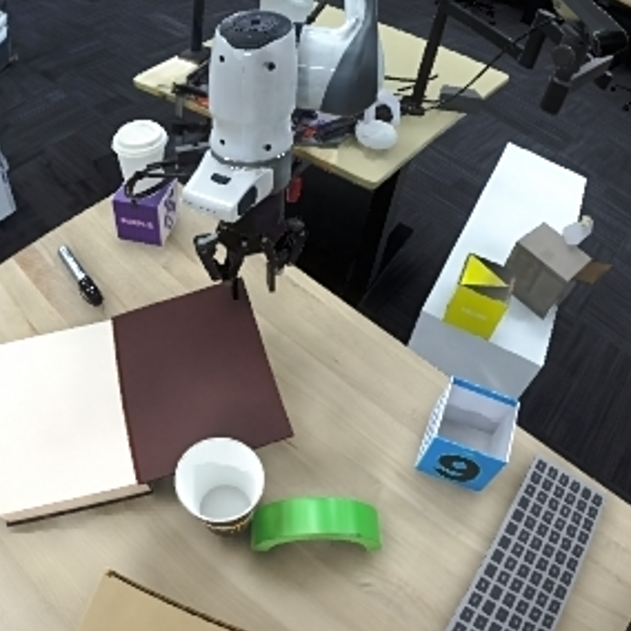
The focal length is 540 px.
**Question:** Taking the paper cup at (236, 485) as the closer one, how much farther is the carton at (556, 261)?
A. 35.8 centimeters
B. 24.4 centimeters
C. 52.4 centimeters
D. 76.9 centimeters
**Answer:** C

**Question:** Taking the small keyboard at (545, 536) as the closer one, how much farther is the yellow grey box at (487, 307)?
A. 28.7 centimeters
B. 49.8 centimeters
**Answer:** B

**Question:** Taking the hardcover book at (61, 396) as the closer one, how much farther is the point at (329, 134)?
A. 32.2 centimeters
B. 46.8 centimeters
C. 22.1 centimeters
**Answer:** B

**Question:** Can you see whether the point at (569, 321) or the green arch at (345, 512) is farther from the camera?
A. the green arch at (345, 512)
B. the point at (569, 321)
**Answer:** B

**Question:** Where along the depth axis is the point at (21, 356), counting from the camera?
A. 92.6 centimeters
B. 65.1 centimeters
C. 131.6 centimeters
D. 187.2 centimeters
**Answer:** B

